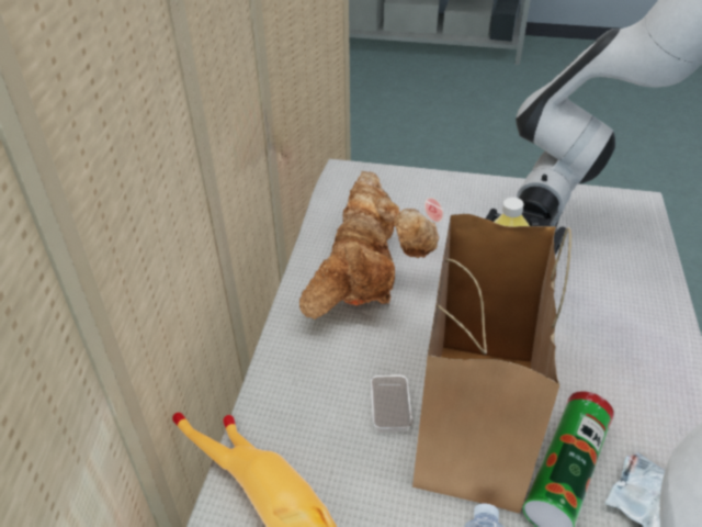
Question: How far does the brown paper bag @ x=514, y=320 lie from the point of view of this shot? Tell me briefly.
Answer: Depth: 3.5 ft.

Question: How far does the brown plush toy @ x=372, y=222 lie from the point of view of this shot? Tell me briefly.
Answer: Depth: 4.1 ft.

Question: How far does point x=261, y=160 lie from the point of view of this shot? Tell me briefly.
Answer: Depth: 5.2 ft.

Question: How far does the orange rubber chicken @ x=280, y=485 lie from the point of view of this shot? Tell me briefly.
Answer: Depth: 2.8 ft.

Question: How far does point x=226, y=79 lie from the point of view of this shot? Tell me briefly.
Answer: Depth: 4.1 ft.

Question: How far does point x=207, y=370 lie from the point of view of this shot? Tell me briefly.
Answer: Depth: 4.0 ft.

